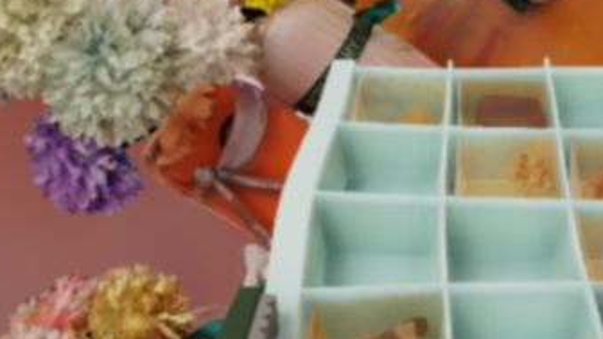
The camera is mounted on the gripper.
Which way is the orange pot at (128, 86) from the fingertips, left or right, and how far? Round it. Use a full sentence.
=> Measured sideways from the fingers, the position of the orange pot at (128, 86) is 12cm to the left.
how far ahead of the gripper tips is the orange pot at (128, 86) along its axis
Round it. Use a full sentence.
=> For the fingertips to be even with the orange pot at (128, 86), the arm must advance 16cm.
